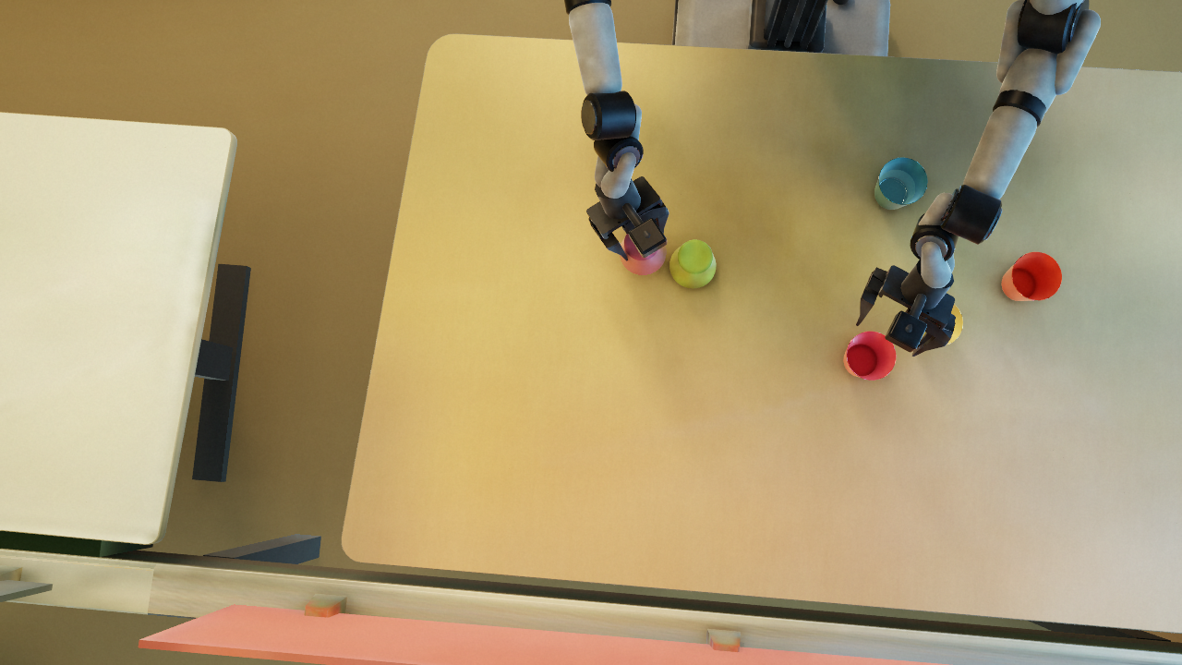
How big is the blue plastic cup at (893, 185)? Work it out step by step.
Actual span ≈ 9.0 cm
Edges: (874, 195), (924, 170)
Span in pixels = √((924 - 874)² + (195 - 170)²) = 56 px
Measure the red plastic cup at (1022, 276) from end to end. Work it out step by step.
Actual span ≈ 8.8 cm
Edges: (1002, 276), (1061, 276)
Span in pixels = 1061 - 1002 = 59 px
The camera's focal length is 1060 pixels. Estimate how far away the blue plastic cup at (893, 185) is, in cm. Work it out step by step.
Distance from the camera = focal length × actual span / span in pixels = 1060 × 9.0 / 56 = 170.4 cm
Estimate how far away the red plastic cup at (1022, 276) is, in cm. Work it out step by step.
Distance from the camera = focal length × actual span / span in pixels = 1060 × 8.8 / 59 = 158.1 cm
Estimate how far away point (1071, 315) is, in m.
1.699
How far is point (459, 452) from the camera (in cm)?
172.0
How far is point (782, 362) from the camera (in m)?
1.712
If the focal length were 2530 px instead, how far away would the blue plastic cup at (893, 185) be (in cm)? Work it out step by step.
Distance from the camera = focal length × actual span / span in pixels = 2530 × 9.0 / 56 = 406.6 cm
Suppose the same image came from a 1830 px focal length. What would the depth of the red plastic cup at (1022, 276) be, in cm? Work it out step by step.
Distance from the camera = focal length × actual span / span in pixels = 1830 × 8.8 / 59 = 272.9 cm
